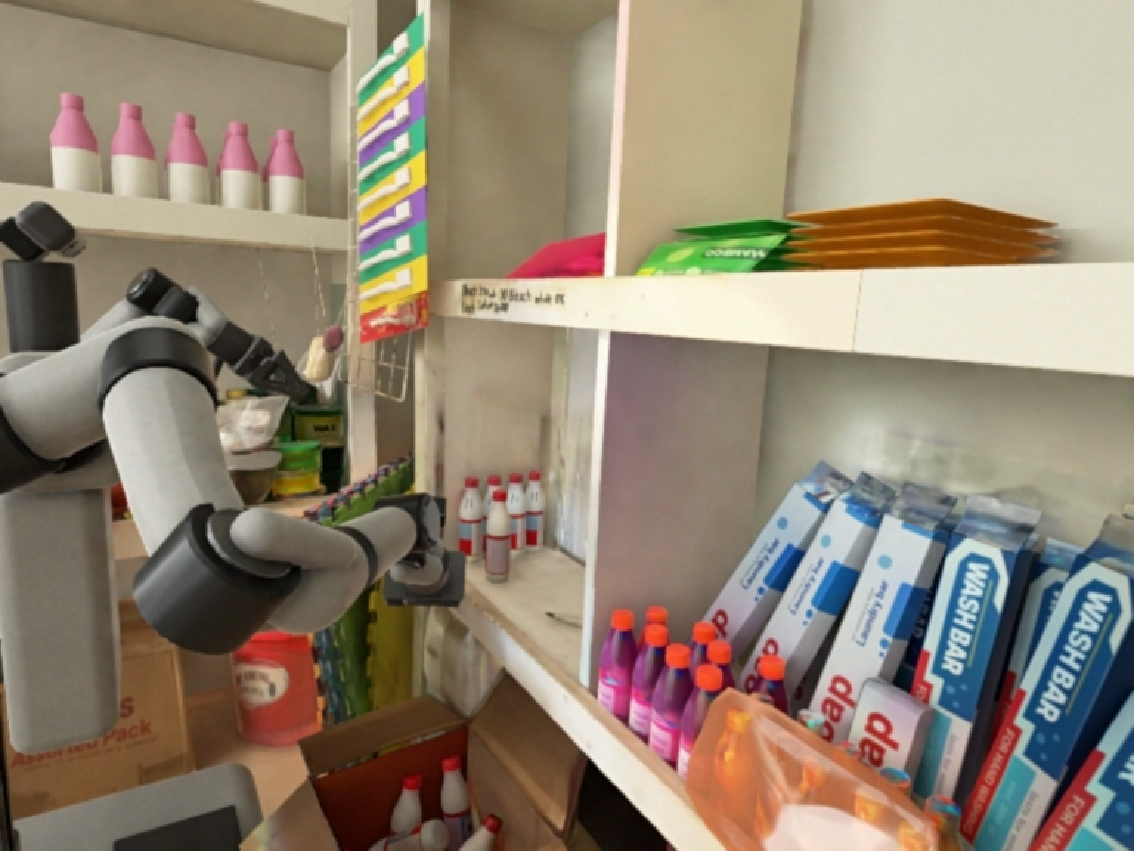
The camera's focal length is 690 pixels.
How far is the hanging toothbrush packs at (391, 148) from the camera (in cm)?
104.0
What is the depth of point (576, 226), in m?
1.210
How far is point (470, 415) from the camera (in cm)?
119.7
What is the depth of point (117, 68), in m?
1.353
